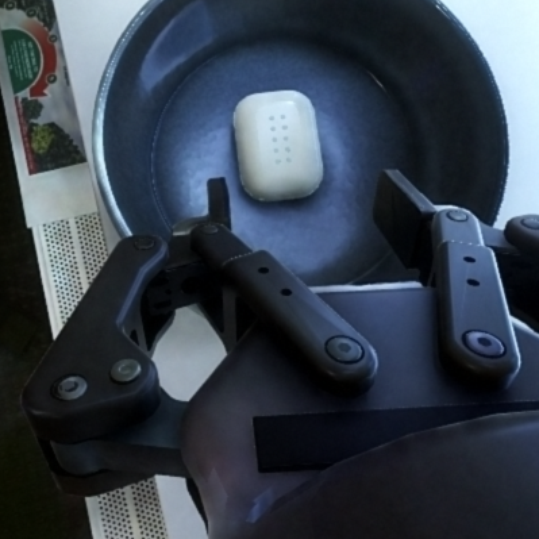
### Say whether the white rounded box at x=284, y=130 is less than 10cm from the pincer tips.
yes

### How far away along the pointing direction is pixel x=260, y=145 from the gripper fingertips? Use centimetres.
6.3cm

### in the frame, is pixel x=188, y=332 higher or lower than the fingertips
lower

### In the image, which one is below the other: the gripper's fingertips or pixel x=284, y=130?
the gripper's fingertips

